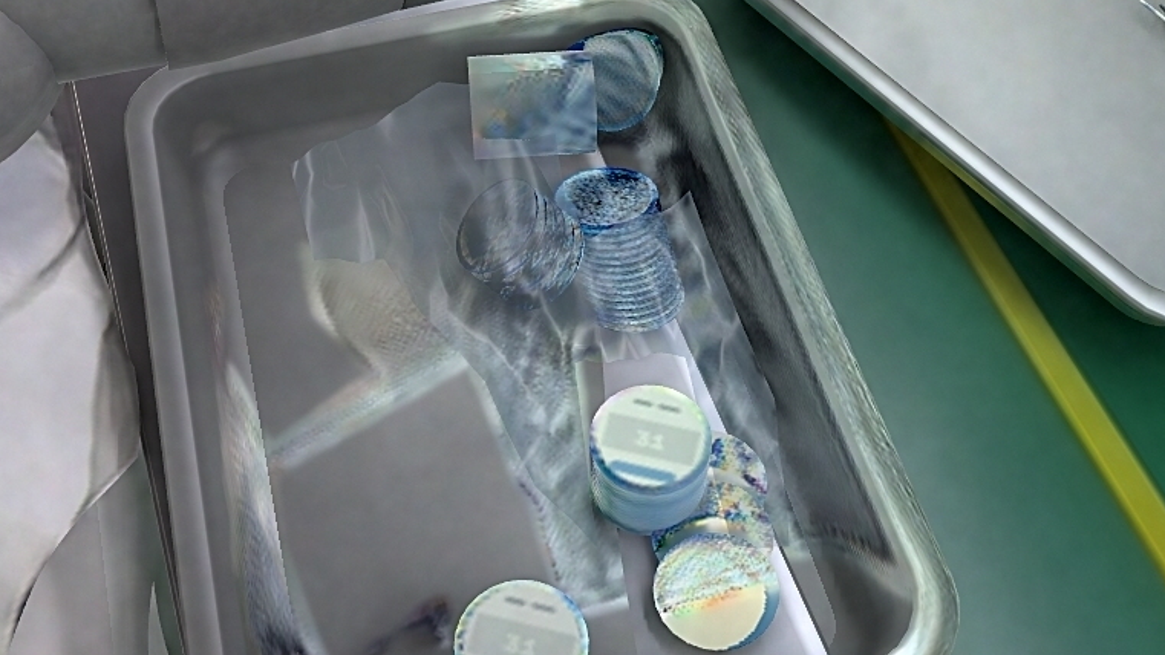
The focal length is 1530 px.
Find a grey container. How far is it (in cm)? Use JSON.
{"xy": [332, 551], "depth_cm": 61.5}
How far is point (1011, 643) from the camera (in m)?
0.628
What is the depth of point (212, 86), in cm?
71.3
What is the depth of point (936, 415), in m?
0.692
